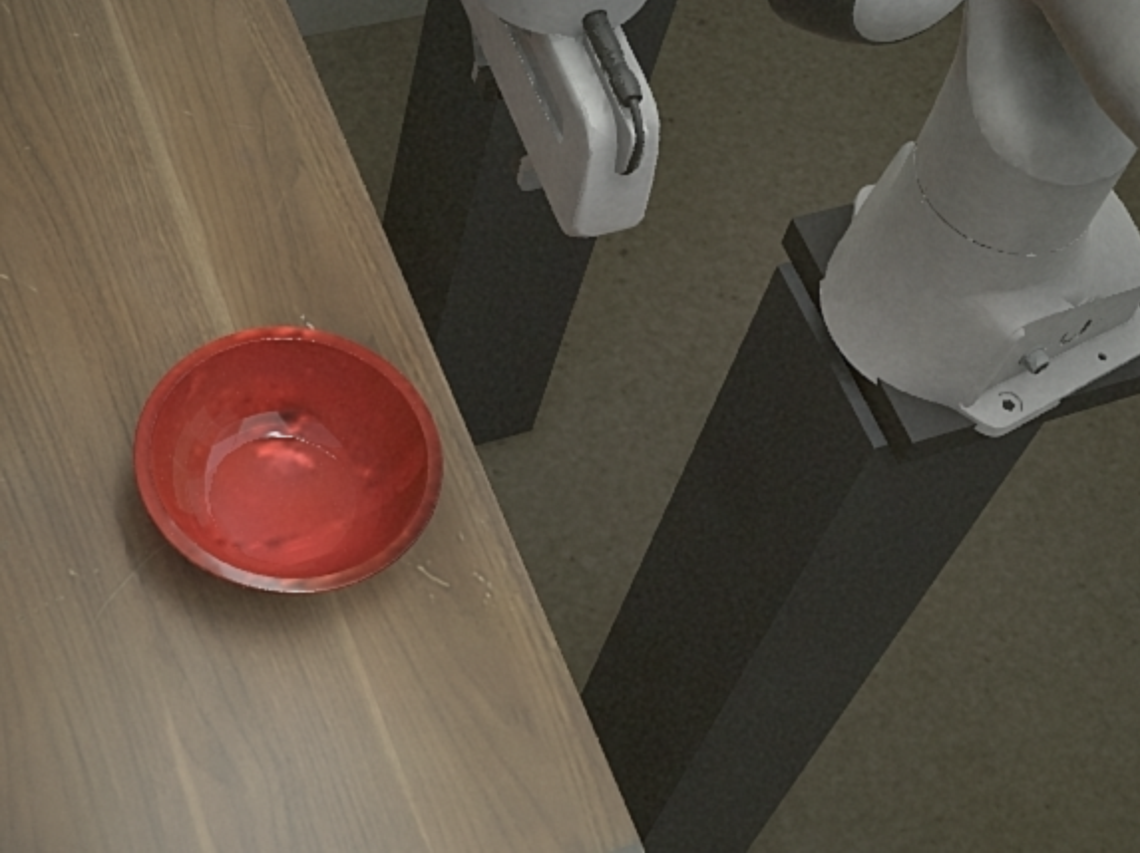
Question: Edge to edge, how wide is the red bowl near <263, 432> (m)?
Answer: 0.17

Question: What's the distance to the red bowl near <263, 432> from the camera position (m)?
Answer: 1.33

